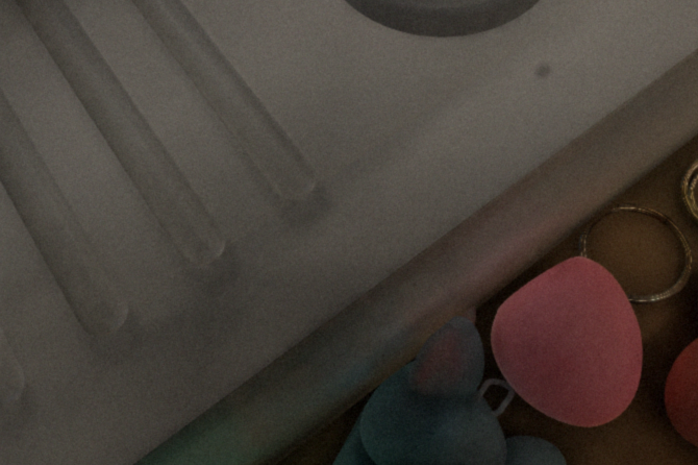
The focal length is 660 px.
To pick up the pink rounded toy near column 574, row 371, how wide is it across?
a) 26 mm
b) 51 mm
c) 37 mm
c) 37 mm
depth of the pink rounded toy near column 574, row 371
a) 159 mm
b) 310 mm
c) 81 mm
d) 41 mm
a) 159 mm
